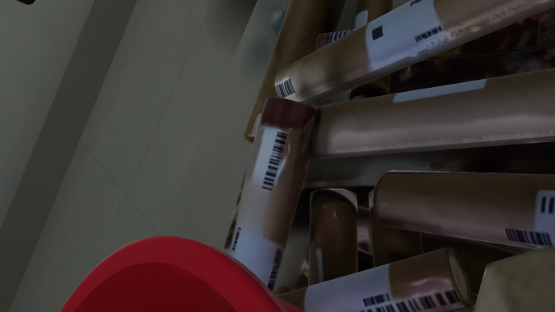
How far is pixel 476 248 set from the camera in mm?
429

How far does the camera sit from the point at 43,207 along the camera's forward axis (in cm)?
139.1

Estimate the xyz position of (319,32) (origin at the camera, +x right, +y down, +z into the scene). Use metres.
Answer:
(0.055, -0.164, 0.595)

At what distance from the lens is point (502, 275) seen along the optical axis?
31.3 cm

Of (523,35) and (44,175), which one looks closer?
(523,35)

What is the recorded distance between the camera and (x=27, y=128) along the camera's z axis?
1.313 m

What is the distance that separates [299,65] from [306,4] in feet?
0.522

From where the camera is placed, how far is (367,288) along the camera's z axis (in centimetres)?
36.4

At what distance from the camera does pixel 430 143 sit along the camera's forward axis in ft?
1.180

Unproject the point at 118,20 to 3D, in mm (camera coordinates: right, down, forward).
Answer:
(-480, -409, 1368)

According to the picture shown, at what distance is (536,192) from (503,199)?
0.022 metres

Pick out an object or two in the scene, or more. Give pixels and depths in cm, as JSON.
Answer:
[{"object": "long cardboard tube", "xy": [535, 212], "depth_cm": 29.4}]

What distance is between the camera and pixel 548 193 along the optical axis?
0.958 ft

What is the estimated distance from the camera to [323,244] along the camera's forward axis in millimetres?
446

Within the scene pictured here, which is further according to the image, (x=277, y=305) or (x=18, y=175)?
(x=18, y=175)

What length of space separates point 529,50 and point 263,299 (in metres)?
0.409

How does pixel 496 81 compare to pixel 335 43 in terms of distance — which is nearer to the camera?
pixel 496 81

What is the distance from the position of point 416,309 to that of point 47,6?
50.87 inches
